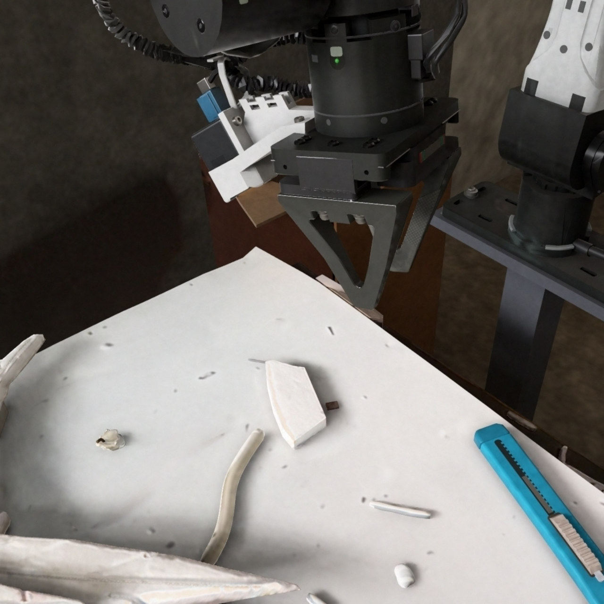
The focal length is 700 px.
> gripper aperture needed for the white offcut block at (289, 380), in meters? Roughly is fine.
0.03
